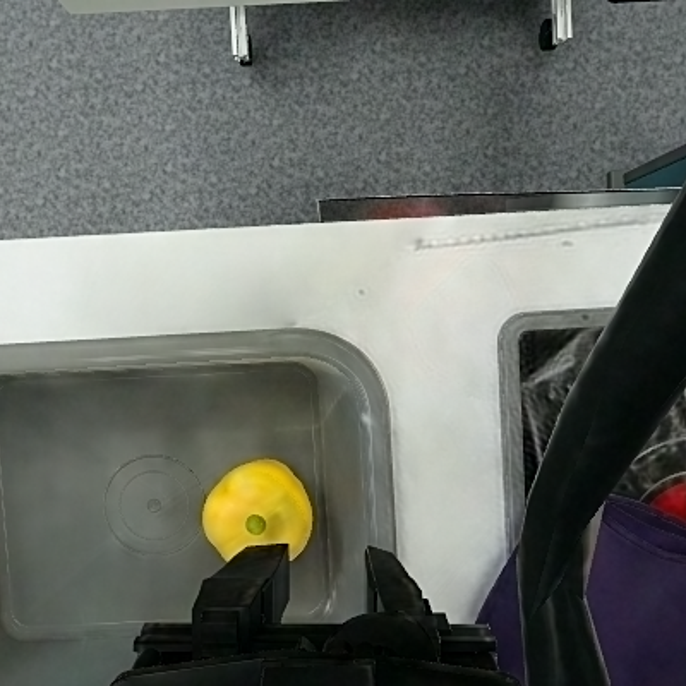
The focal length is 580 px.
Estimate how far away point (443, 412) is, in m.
0.255
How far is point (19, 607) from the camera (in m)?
0.323
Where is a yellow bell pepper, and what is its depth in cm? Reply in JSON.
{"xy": [268, 508], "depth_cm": 26.5}
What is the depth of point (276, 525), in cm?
26.6
